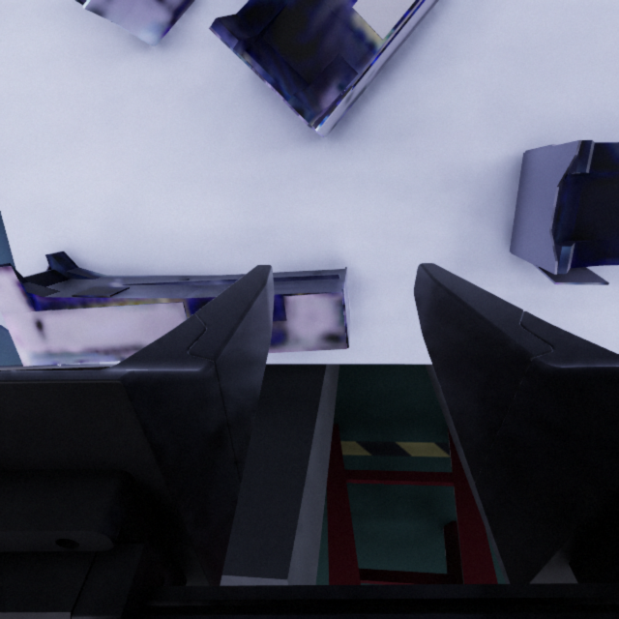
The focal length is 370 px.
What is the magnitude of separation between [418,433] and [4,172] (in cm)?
98.0

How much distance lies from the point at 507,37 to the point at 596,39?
0.111 feet

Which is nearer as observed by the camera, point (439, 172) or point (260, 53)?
point (260, 53)

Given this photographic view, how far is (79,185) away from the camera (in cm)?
19.2

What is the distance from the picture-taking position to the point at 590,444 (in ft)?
0.165

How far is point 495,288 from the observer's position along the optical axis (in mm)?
182

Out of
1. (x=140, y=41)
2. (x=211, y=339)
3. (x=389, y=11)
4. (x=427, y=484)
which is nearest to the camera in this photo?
(x=211, y=339)

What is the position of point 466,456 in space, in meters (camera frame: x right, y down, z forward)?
(0.036, 0.034, 0.085)

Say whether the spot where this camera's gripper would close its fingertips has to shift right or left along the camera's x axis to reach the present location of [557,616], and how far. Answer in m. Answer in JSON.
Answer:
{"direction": "right", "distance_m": 0.017}

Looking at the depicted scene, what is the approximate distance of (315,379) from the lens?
21.83 inches

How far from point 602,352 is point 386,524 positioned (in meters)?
1.205

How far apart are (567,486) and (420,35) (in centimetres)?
17.1

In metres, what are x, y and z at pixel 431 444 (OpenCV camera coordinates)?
(0.322, 0.355, 0.978)

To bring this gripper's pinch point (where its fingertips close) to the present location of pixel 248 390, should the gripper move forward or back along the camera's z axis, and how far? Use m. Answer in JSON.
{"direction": "back", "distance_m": 0.028}

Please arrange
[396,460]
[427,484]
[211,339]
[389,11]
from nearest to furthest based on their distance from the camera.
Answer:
[211,339] → [389,11] → [427,484] → [396,460]

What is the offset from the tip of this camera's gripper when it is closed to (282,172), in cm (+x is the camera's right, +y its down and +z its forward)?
(-2.3, -5.7, 6.7)

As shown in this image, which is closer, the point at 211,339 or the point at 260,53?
the point at 211,339

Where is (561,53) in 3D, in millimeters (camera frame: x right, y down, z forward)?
(102, -103, 150)

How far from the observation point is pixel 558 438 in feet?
0.184

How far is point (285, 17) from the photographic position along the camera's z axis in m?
0.130

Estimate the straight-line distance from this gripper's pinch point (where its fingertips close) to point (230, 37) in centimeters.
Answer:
8.8

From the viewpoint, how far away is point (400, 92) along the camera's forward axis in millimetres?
161

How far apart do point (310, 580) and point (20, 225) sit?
0.396 meters

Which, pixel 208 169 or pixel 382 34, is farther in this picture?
pixel 208 169

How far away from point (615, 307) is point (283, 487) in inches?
11.86

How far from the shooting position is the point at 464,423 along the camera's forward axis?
0.084 meters

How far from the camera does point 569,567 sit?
6.2 centimetres
